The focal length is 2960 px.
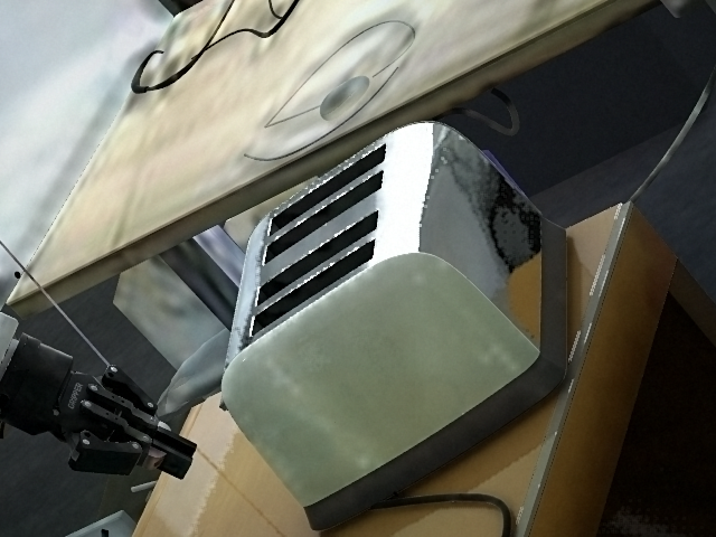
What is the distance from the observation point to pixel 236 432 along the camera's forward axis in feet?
9.277

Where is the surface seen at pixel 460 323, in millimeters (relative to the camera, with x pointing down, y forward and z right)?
(45, 2427, 84)

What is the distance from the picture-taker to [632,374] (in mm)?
2527

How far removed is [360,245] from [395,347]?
0.095 meters

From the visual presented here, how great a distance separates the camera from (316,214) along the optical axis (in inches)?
102.86

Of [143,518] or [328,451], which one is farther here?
[143,518]

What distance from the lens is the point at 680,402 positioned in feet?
8.881

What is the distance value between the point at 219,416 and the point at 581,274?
0.462 m

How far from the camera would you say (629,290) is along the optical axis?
8.453 ft

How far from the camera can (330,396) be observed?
246.5 cm

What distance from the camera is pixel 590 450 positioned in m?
2.429

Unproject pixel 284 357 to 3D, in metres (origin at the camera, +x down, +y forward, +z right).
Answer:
(0.074, 2.457, -0.061)

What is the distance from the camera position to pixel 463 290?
2.419m

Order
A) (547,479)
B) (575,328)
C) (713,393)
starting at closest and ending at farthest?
(547,479) < (575,328) < (713,393)

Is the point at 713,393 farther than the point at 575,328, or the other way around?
the point at 713,393

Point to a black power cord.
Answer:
[450,499]

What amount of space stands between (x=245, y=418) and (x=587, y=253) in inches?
13.89

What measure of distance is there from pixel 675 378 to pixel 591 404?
9.95 inches
